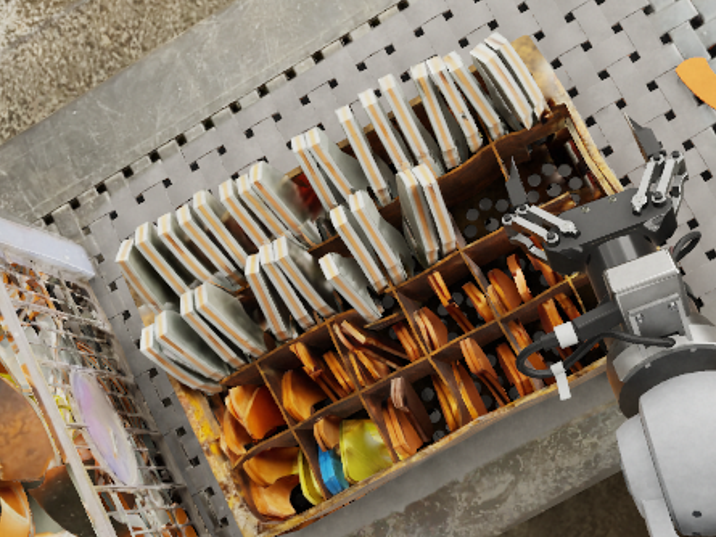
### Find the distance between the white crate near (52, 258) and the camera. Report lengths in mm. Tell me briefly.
That's 1175 mm.

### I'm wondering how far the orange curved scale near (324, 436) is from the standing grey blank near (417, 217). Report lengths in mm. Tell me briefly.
About 212 mm.

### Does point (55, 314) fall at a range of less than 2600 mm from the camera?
Yes.

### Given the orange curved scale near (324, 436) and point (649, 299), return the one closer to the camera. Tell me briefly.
Point (649, 299) is nearer.

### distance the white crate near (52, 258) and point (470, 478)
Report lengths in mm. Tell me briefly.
Roughly 450 mm.

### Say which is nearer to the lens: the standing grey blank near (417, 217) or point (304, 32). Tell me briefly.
The standing grey blank near (417, 217) is the nearer one.

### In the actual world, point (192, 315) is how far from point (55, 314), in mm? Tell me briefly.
About 166 mm, straight-line.

